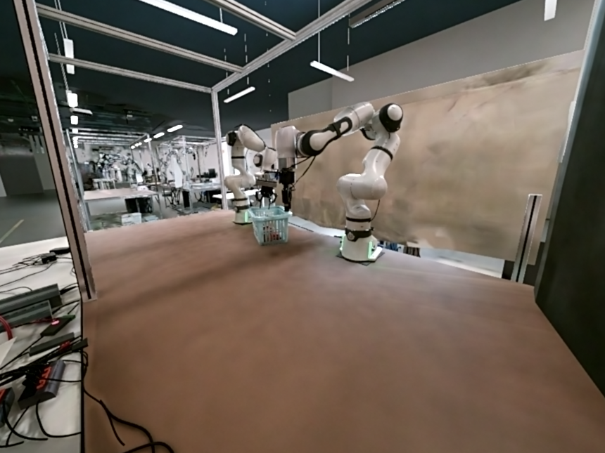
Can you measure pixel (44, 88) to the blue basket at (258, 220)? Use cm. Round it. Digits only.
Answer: 89
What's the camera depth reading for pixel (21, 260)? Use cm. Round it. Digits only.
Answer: 107
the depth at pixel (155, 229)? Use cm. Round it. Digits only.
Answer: 162
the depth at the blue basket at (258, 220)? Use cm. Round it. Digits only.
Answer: 118
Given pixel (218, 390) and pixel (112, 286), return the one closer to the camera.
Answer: pixel (218, 390)
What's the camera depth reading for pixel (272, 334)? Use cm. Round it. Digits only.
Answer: 61
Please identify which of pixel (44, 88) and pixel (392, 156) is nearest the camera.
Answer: pixel (44, 88)
